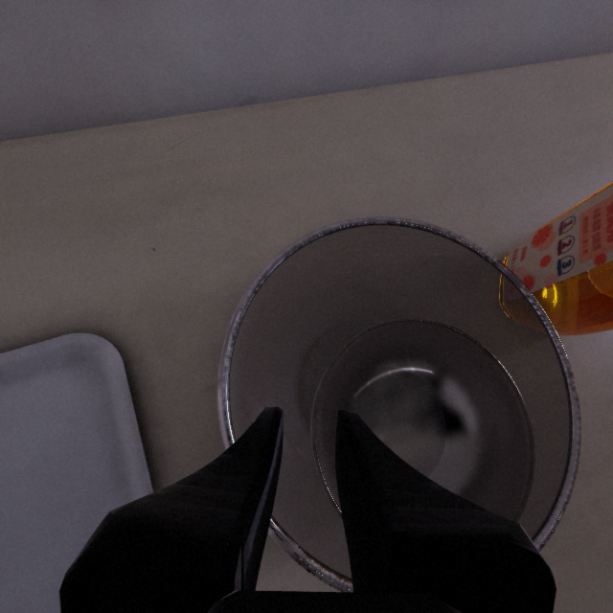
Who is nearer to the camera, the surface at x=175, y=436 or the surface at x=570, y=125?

surface at x=175, y=436

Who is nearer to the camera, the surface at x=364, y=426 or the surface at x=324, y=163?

surface at x=364, y=426

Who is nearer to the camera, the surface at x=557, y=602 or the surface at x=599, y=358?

surface at x=557, y=602

